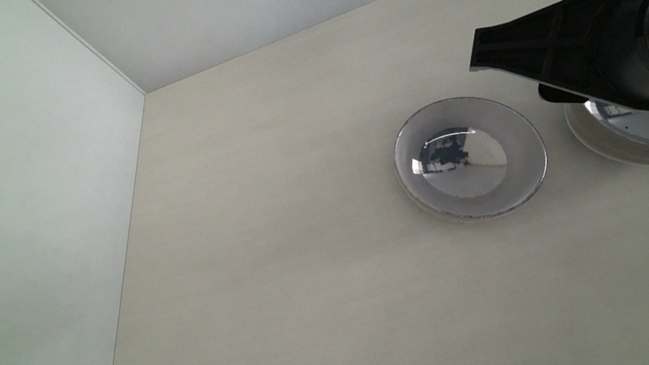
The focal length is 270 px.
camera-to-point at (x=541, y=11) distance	139 millimetres.
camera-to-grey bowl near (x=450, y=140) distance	343 millimetres.
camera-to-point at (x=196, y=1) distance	453 millimetres.
